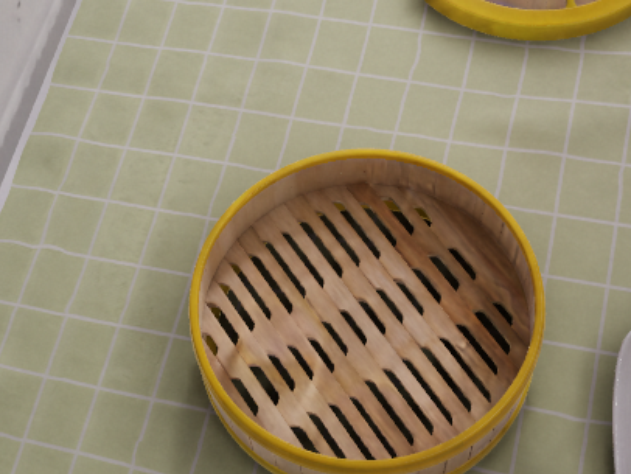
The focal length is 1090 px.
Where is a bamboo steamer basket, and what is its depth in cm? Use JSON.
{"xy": [508, 282], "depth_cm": 70.3}
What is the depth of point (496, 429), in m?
0.660
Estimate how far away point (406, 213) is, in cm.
73.5
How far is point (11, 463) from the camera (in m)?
0.732
